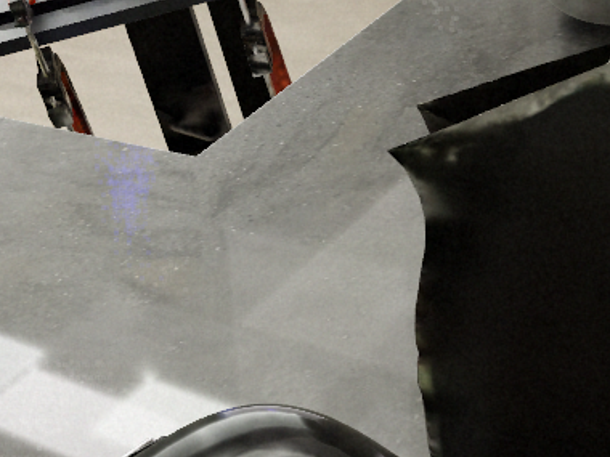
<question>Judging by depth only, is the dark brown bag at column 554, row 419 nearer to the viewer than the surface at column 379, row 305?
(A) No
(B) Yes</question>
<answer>B</answer>
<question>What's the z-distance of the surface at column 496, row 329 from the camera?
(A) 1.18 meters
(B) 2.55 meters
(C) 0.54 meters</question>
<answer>C</answer>
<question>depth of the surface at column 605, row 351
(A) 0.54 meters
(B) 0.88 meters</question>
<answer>A</answer>
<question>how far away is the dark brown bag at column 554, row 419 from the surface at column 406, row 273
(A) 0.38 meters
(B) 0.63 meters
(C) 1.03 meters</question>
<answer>A</answer>
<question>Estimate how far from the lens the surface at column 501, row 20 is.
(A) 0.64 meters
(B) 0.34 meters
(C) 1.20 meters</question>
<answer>C</answer>
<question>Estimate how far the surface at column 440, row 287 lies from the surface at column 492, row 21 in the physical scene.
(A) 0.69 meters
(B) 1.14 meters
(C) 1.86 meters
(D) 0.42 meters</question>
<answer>A</answer>
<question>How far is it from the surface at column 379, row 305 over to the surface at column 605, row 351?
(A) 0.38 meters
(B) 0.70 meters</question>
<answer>A</answer>
